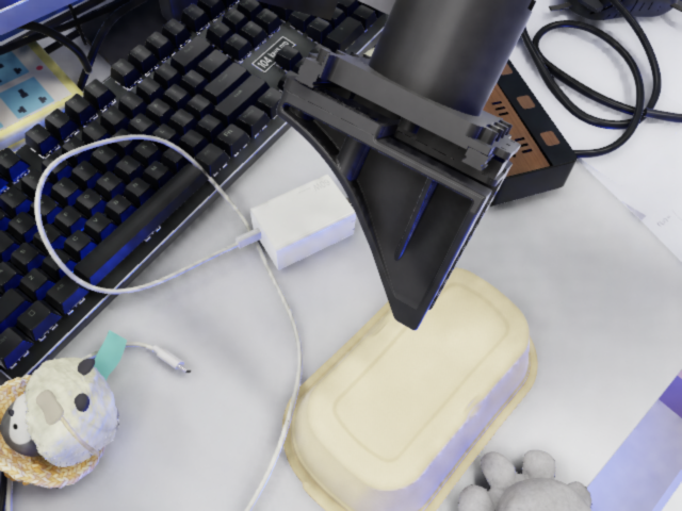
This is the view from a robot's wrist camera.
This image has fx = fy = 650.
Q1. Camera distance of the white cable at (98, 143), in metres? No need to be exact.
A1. 0.45

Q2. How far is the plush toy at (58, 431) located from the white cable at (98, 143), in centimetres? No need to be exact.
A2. 20

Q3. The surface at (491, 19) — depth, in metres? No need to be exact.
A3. 0.27

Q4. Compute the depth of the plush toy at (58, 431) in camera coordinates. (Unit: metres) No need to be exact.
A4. 0.36

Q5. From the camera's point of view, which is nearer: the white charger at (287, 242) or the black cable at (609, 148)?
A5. white charger

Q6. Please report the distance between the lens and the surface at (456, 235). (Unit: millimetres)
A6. 279

